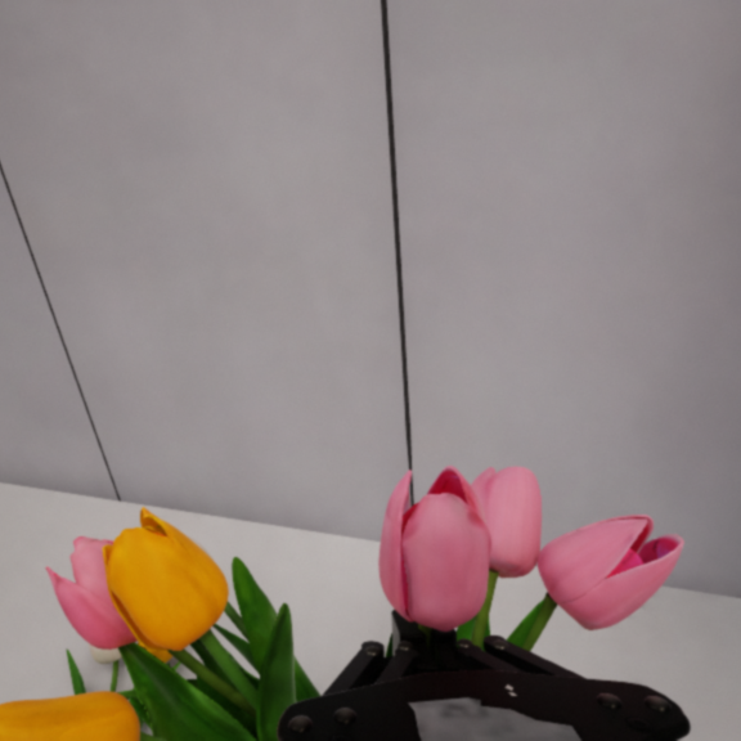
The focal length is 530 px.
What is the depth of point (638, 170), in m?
0.376
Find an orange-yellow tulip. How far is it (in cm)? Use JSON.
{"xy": [164, 616], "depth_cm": 17.3}
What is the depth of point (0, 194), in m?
0.560
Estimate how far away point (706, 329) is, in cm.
40.7
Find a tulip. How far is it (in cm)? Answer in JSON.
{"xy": [456, 542], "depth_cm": 13.9}
